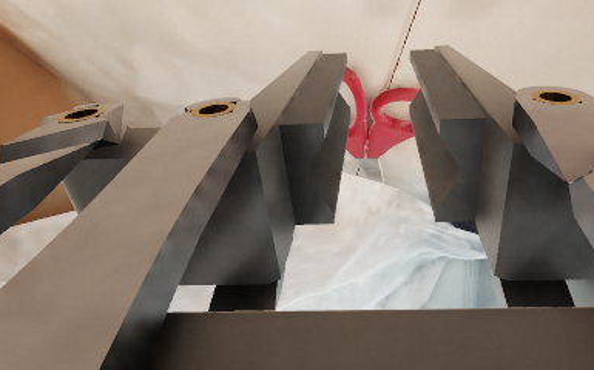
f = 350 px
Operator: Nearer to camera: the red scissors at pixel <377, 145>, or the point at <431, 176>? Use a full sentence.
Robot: Of the red scissors at pixel <377, 145> and the point at <431, 176>, the one in front from the camera's view is the point at <431, 176>.
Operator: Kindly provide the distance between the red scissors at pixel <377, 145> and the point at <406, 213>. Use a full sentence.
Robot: The straight-line distance between the red scissors at pixel <377, 145> and the point at <406, 213> is 8.0 cm.
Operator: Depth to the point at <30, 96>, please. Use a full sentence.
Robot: The point at <30, 96> appears at a camera distance of 23.8 cm.
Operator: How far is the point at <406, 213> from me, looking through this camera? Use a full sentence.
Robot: The distance between the lens and the point at <406, 213> is 27.4 cm.
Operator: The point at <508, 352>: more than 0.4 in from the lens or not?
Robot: Yes
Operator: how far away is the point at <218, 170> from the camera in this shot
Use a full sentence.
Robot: The depth of the point at <218, 170> is 3.9 cm.
